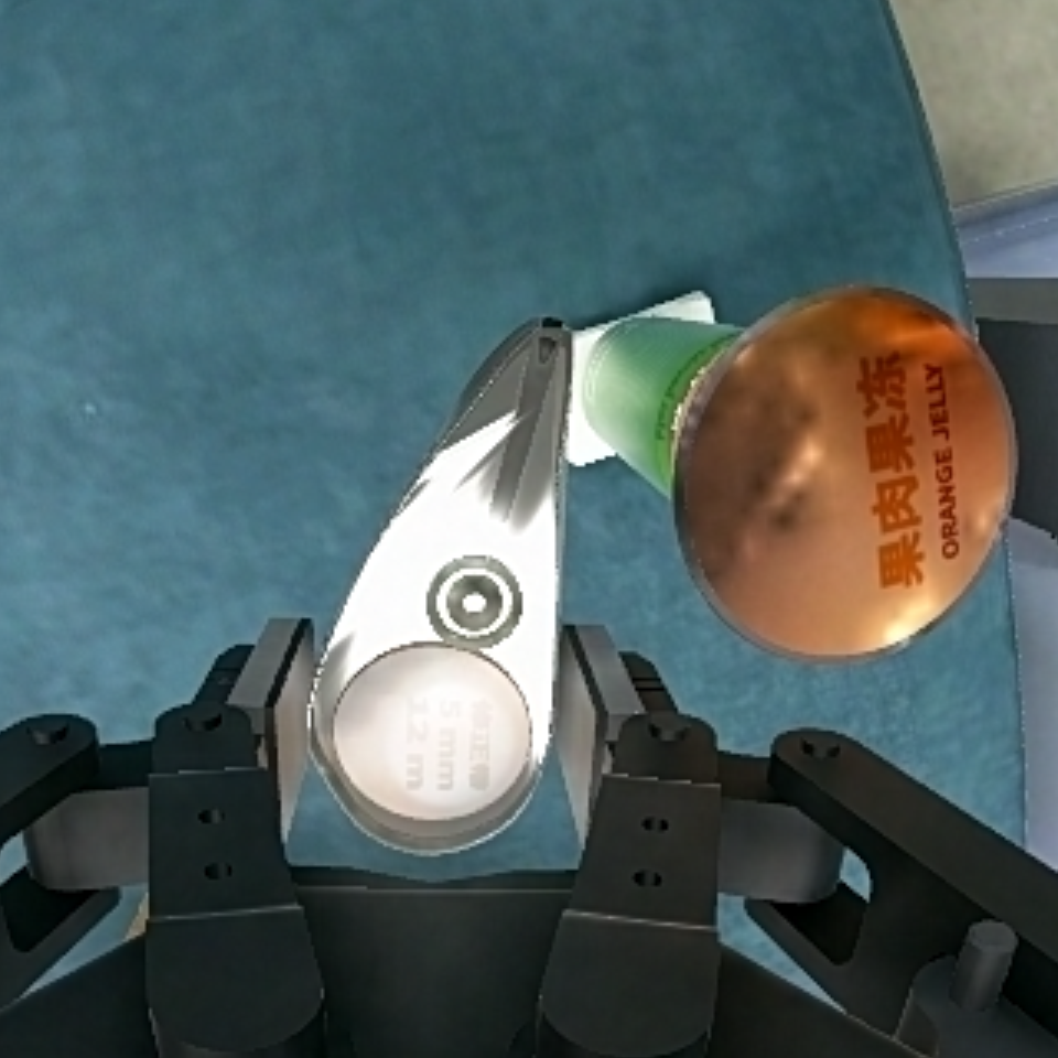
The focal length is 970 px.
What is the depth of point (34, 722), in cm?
10.5
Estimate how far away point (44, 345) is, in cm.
38.5
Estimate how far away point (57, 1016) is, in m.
0.06
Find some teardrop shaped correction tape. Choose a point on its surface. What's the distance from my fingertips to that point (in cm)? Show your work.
Where the fingertips would meet: pixel (435, 688), depth: about 15.4 cm
Teardrop shaped correction tape: pixel (388, 732), depth: about 15.0 cm
Ahead = object depth - fingertip depth = 15.0 - 15.4 = -0.4 cm
Right of the fingertips: about -0.7 cm
Down from the fingertips: about 0.6 cm
Distance = sqrt(ahead^2 + right^2 + down^2) = sqrt((-0.4)^2 + (-0.7)^2 + 0.6^2) = 1.0 cm
